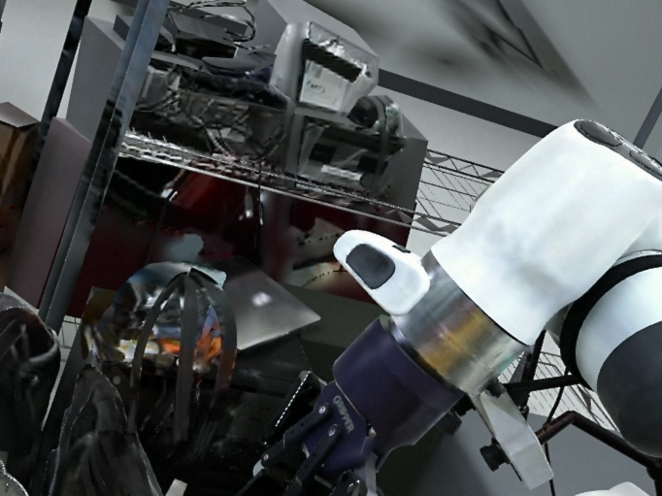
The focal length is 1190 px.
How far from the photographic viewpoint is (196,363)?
201.2cm

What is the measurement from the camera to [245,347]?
212.5 centimetres

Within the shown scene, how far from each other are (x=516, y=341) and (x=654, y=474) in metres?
0.781

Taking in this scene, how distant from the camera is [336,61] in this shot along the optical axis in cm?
234.1

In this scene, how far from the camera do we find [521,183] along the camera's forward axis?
2.330ft

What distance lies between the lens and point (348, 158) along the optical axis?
236.3 centimetres

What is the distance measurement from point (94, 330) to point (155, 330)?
0.118m

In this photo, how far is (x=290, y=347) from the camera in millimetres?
2241

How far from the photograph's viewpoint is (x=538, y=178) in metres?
0.705

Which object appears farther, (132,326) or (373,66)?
(373,66)

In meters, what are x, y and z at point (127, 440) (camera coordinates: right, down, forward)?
(-0.325, 0.307, 1.894)

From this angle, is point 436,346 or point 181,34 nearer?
point 436,346

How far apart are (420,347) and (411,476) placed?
6.160 ft

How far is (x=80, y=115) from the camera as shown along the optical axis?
94.58 inches

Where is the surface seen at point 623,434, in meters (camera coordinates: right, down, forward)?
(0.175, 0.112, 0.711)

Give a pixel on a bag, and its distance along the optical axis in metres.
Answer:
(83, 474), 1.867 metres

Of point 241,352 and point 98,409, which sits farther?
point 241,352

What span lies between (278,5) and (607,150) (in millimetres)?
1796
